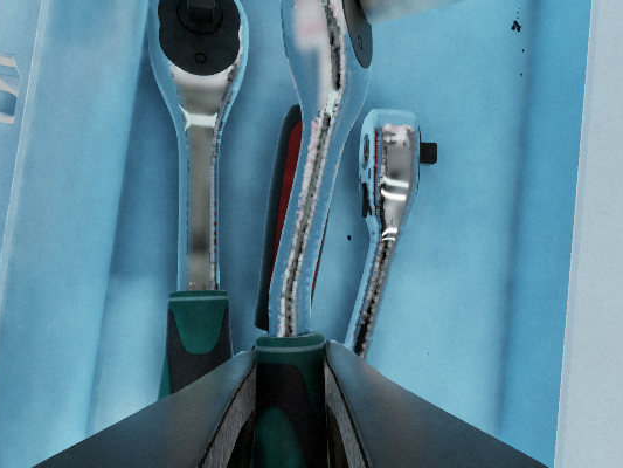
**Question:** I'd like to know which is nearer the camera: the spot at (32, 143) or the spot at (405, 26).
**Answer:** the spot at (32, 143)

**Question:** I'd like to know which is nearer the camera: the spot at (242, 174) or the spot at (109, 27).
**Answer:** the spot at (109, 27)

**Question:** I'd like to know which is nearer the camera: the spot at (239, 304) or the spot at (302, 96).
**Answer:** the spot at (302, 96)

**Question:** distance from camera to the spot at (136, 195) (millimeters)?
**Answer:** approx. 132 millimetres

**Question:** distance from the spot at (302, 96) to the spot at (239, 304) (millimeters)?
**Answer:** approx. 72 millimetres

